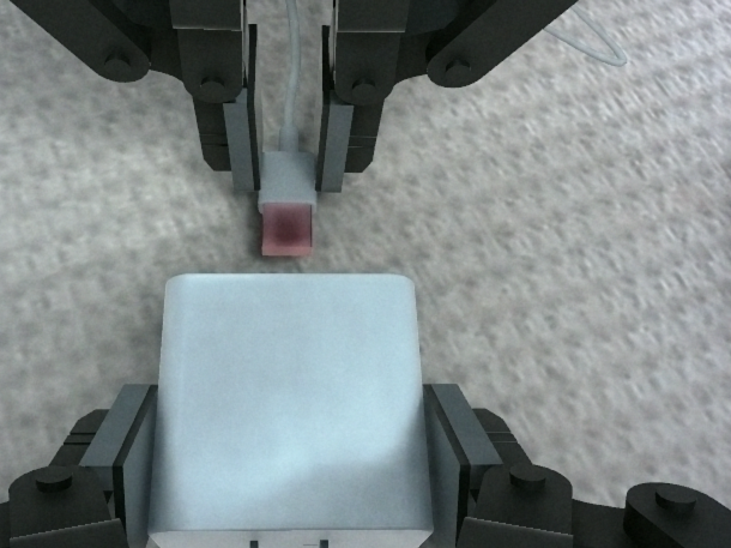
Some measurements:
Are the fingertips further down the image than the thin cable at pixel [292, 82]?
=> yes
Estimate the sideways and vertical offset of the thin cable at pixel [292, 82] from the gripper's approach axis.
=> 0.001 meters right; 0.066 meters up
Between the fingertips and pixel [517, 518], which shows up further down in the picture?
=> pixel [517, 518]
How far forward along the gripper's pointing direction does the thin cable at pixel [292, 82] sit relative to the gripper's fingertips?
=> 0.081 meters
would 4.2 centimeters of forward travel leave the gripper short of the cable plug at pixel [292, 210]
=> yes
